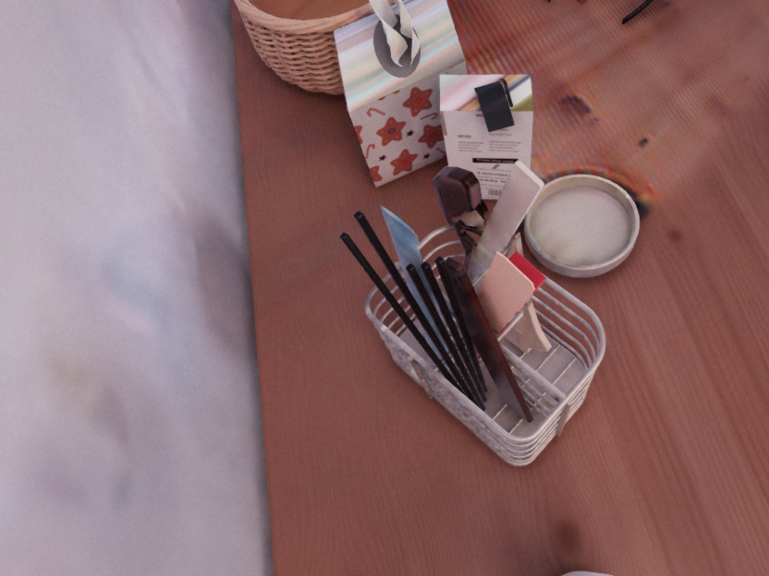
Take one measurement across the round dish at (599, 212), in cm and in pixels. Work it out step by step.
Actual span ≈ 10.0 cm
Opposite edges: (554, 272), (610, 180)
Span in pixels = √((610 - 554)² + (272 - 180)²) = 108 px
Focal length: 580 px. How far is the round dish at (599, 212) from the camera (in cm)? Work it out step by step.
Distance = focal length × actual span / span in pixels = 580 × 10.0 / 108 = 53.7 cm
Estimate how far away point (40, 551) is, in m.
0.244
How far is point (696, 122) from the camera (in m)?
0.557
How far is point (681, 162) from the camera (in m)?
0.541
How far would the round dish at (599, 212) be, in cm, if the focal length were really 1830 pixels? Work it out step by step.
Distance = focal length × actual span / span in pixels = 1830 × 10.0 / 108 = 169.4 cm
